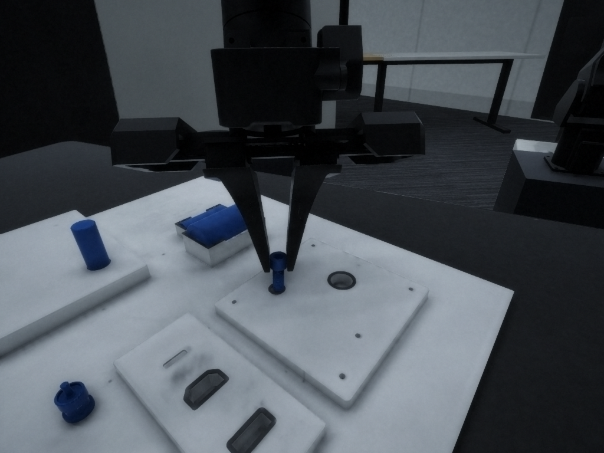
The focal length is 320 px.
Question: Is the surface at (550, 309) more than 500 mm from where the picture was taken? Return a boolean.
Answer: false

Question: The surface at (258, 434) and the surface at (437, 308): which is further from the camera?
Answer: the surface at (437, 308)

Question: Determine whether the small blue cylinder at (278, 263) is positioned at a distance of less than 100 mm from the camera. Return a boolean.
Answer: false

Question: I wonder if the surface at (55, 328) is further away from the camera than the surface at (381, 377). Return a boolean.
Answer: true

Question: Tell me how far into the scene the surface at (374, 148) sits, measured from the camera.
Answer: ~191 mm

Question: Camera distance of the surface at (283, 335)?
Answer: ~200 mm

